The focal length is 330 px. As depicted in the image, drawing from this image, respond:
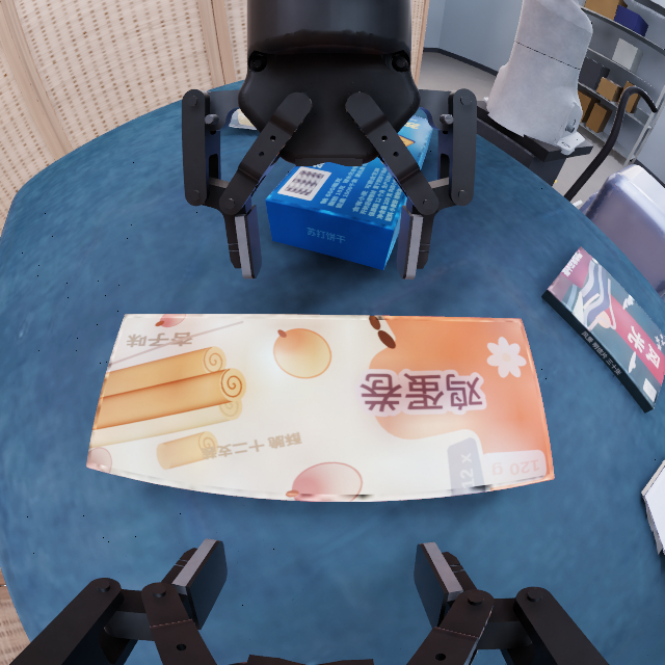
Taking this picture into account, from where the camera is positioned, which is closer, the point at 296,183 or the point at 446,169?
the point at 446,169

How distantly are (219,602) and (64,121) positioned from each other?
1.064 m

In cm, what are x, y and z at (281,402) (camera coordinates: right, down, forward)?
(-2.2, 3.0, 13.7)

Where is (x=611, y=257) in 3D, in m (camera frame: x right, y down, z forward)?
(0.322, -0.087, 0.271)

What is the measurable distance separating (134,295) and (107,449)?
0.155 meters

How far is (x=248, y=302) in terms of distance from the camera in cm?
23.3

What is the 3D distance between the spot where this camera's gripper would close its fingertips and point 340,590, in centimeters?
5.4

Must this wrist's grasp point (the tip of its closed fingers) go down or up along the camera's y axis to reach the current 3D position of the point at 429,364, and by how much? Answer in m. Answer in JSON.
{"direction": "up", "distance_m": 0.082}

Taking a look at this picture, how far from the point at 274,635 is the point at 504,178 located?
0.477m

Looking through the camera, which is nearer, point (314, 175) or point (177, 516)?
point (177, 516)

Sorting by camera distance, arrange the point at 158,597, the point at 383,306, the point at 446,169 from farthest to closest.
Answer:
1. the point at 383,306
2. the point at 446,169
3. the point at 158,597

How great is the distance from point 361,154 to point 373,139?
0.011m

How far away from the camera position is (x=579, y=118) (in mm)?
364

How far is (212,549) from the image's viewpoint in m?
0.101

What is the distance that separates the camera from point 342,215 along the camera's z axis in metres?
0.214

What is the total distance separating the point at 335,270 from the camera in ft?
0.812

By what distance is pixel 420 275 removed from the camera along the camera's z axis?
0.246 metres

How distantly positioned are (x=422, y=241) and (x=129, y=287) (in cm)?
23.7

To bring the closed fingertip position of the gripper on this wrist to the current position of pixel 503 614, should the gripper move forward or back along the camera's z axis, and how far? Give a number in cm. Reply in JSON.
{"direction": "back", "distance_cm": 5.3}

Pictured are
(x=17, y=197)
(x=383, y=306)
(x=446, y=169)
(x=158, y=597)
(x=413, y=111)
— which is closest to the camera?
(x=158, y=597)

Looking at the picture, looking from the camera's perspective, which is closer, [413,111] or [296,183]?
[413,111]

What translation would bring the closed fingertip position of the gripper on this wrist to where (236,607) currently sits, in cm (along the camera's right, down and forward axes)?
(-4.9, 6.0, 1.8)

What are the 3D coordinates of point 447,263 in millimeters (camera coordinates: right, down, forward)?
(95, -57, 253)

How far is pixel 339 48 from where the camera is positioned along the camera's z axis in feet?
0.303

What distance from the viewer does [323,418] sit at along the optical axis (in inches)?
5.28

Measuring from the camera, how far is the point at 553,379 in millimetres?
202

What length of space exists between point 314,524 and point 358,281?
6.71 inches
